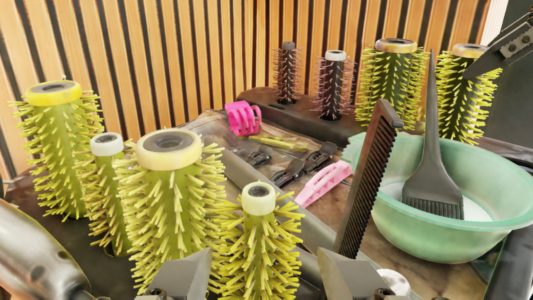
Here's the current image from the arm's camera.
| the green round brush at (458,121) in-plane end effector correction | right: 195 mm, then up: 54 mm |
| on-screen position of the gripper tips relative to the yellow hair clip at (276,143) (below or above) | below |
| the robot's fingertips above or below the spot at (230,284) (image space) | above |
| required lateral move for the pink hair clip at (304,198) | right |
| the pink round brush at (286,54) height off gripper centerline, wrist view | up: 138 mm |
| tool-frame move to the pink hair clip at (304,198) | right: 39 mm, then down: 12 mm, then forward: 151 mm |
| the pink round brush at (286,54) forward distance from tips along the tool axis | 305 mm |
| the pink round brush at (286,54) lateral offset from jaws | right: 36 mm |
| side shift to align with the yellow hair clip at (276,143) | right: 21 mm |
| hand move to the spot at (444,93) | right: 176 mm, then up: 81 mm, then forward: 184 mm |
